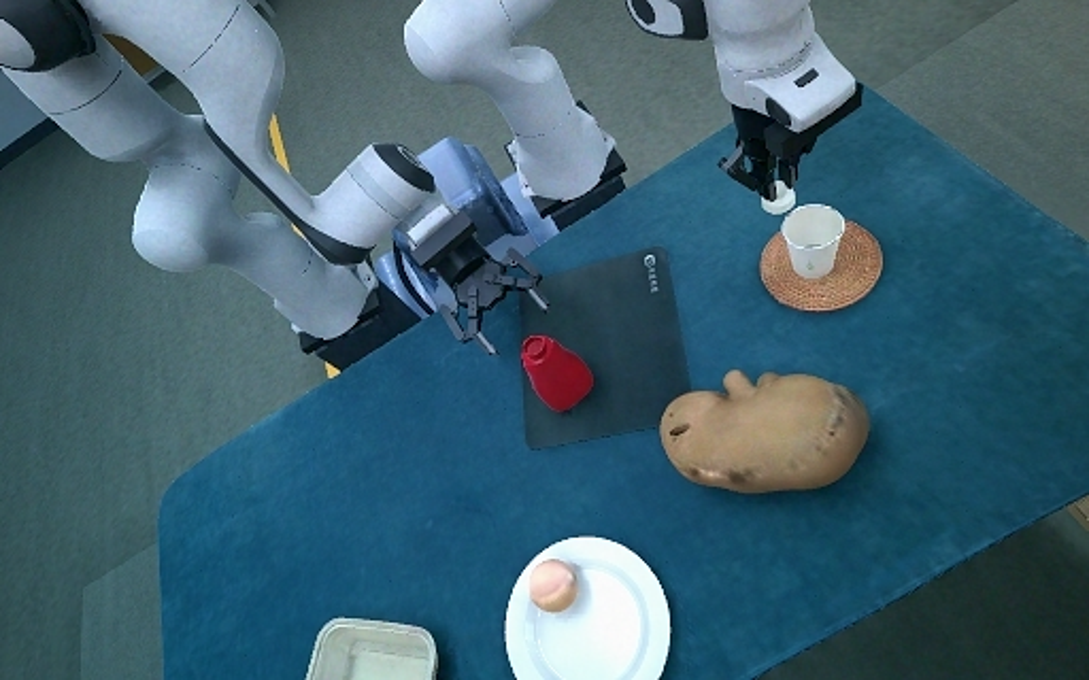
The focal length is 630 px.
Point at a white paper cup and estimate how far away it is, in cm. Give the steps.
Position in the image: (809, 256)
Edges: (812, 204), (812, 278)
Size in pixels = 278 − 204 = 74 px
Physical size ≈ 9.9 cm
Distance from the camera = focal length × physical size ÷ size in pixels = 630 × 9.9 ÷ 74 = 84.3 cm
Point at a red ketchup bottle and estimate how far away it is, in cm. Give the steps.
Position in the image: (554, 372)
Edges: (534, 389), (572, 351)
Size in pixels = √((572 − 534)² + (389 − 351)²) = 54 px
Physical size ≈ 7.3 cm
Distance from the camera = focal length × physical size ÷ size in pixels = 630 × 7.3 ÷ 54 = 85.2 cm
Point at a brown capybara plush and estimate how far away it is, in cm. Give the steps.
Position in the image: (775, 423)
Edges: (659, 426), (867, 439)
Size in pixels = √((867 − 659)² + (439 − 426)²) = 208 px
Physical size ≈ 22.6 cm
Distance from the camera = focal length × physical size ÷ size in pixels = 630 × 22.6 ÷ 208 = 68.5 cm
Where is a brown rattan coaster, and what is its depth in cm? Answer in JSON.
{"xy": [862, 275], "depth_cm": 84.7}
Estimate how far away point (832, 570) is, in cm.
70.8
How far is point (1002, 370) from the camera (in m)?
0.738
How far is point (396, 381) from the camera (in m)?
1.066
